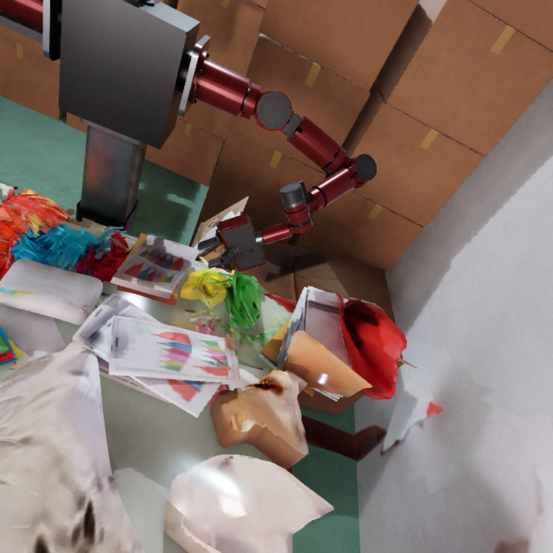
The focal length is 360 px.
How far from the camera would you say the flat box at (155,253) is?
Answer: 1.071 m.
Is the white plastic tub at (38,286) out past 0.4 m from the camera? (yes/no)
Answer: Yes.
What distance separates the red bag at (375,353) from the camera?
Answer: 1.003 m.
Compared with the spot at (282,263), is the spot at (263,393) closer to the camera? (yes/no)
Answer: Yes.
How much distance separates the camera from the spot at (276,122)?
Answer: 1.007 m.
